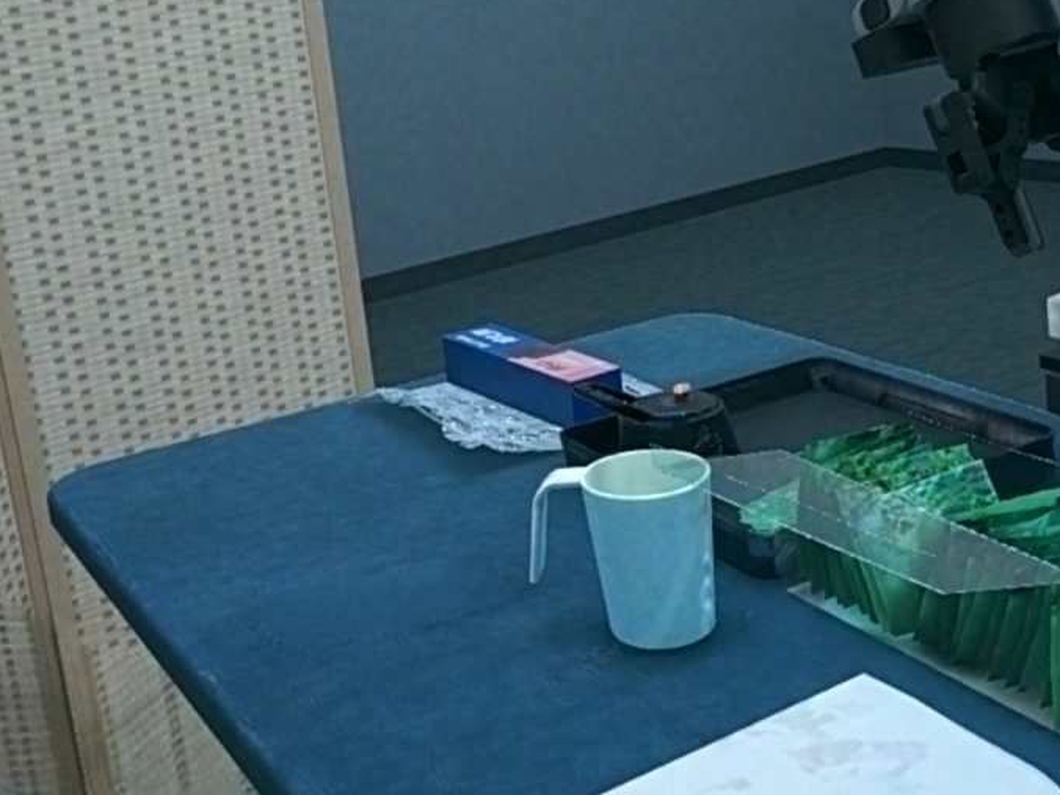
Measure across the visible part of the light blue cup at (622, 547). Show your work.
Physical span ~ 11.3 cm
Edges: (622, 453), (622, 640)
Span in pixels = 640 - 453 = 187 px
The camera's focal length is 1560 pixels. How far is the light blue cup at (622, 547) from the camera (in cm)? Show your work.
Depth = focal length * physical span / span in pixels = 1560 * 11.3 / 187 = 94.3 cm
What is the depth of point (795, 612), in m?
0.961
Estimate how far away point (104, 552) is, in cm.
116.5
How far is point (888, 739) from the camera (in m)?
0.794
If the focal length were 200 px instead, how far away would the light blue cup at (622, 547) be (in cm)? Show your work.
Depth = focal length * physical span / span in pixels = 200 * 11.3 / 187 = 12.1 cm
